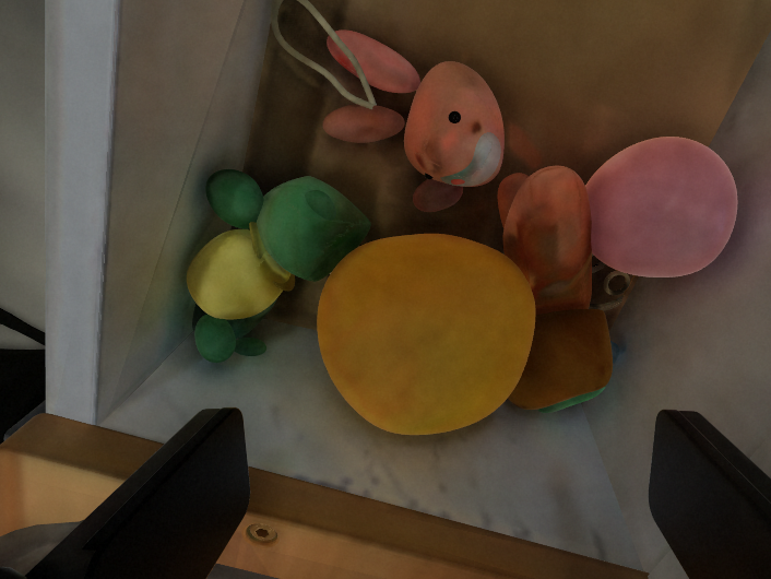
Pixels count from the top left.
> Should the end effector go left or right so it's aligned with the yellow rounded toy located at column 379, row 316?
left
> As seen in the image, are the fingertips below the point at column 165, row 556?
No
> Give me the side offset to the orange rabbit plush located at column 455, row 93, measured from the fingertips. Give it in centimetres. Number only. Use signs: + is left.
-0.3
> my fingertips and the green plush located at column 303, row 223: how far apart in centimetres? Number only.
6.4
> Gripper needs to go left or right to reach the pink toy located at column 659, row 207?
right
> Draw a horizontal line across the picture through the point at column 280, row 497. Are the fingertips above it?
Yes
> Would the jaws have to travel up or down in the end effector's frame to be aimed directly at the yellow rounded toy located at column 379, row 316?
up
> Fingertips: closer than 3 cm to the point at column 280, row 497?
No
